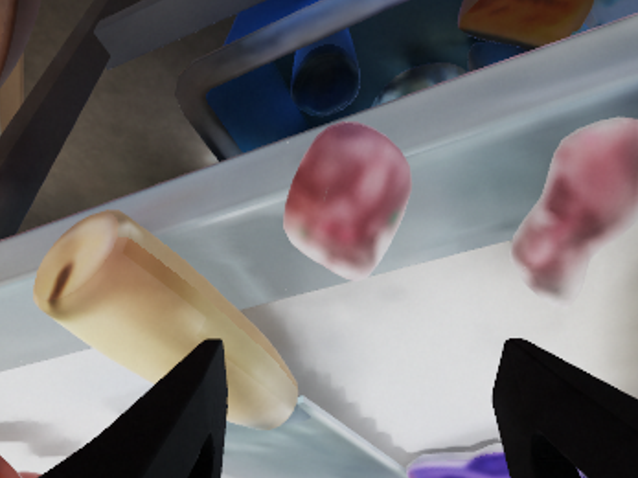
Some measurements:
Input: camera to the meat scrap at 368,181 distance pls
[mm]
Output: 115 millimetres.
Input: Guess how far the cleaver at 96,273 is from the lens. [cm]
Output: 11.3 centimetres.
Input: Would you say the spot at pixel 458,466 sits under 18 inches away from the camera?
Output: Yep.
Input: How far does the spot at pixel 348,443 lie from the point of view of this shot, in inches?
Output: 8.9 inches.
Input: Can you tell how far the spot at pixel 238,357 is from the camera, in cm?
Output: 14.8 centimetres.
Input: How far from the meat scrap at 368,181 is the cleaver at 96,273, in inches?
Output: 2.5 inches.
